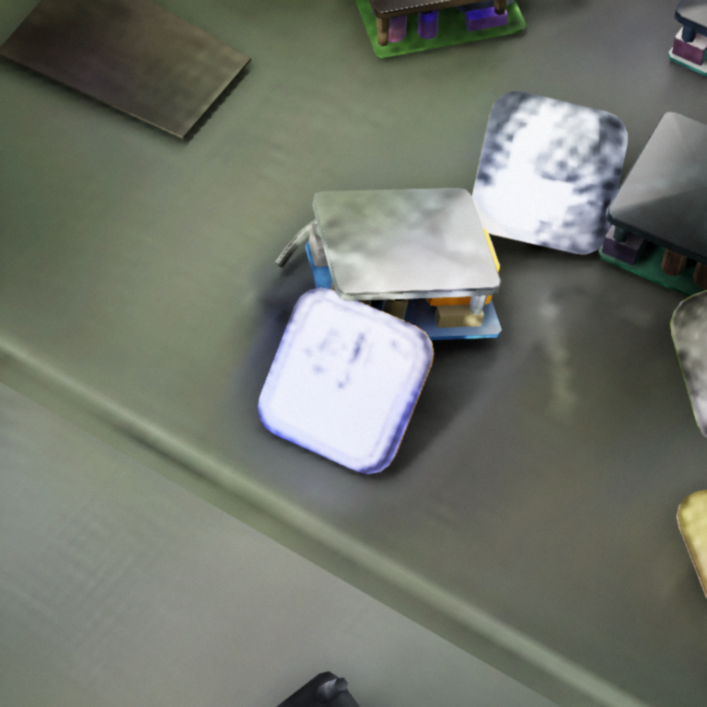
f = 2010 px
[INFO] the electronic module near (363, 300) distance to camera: 51.9cm
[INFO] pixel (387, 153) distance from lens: 57.8cm
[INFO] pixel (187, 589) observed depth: 49.4cm
